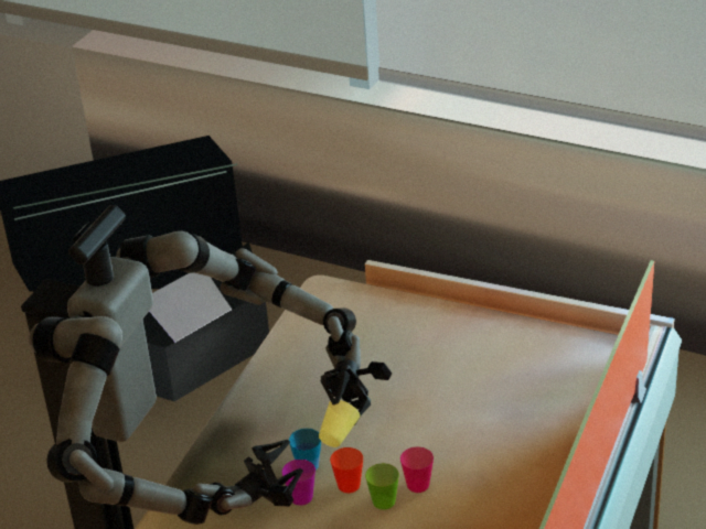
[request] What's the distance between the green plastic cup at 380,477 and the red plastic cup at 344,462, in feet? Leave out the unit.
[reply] 0.3
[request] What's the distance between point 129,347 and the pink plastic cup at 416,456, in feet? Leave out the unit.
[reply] 2.3
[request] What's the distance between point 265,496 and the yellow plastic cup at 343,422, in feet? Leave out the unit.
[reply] 0.9
